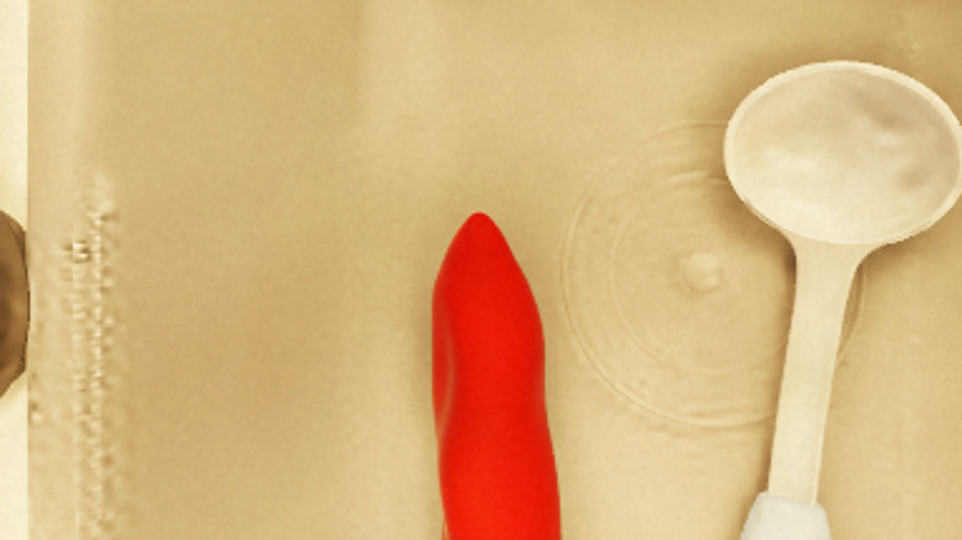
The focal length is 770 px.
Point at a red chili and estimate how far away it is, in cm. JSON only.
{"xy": [475, 448], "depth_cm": 14.1}
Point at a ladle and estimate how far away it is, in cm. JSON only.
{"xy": [830, 121], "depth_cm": 13.7}
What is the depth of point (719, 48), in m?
0.150
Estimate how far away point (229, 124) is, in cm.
13.5
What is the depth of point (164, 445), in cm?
12.4
